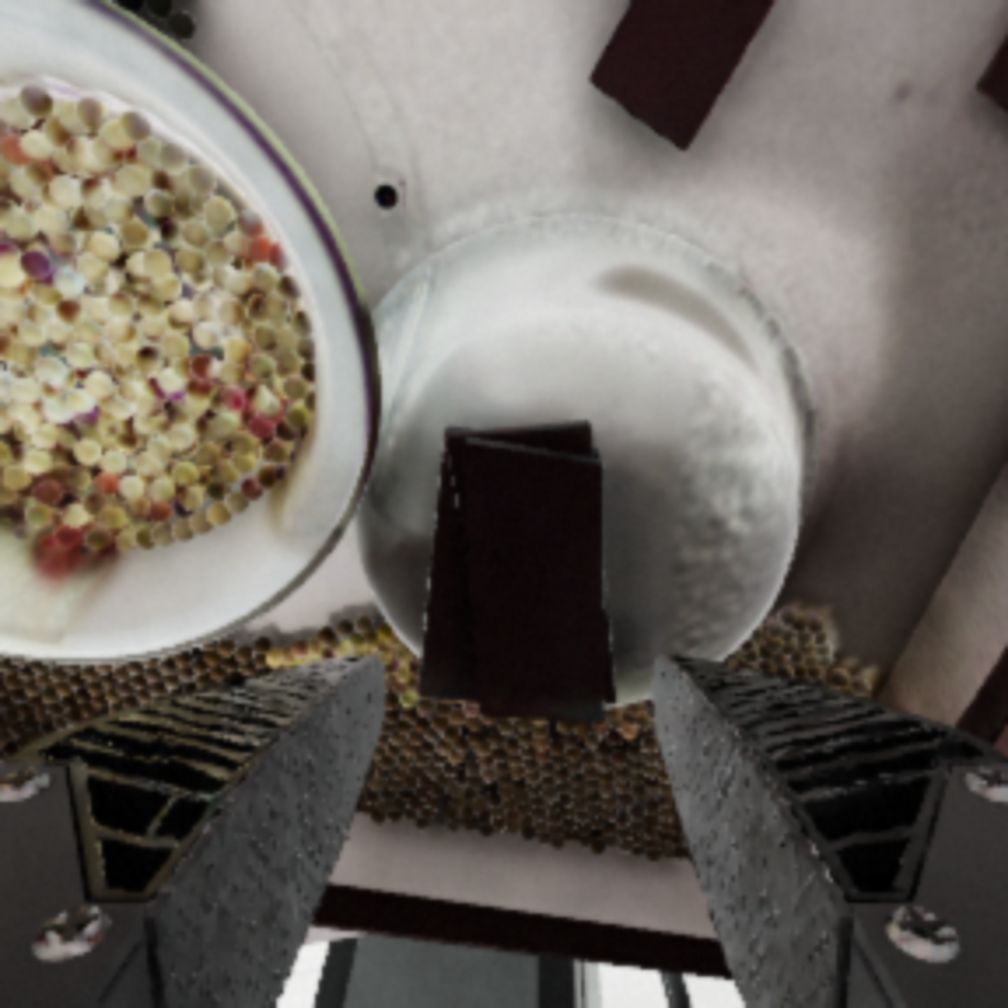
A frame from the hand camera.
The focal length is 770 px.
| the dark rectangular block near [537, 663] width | 0.9 in |
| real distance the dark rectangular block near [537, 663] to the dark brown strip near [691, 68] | 4.3 in |
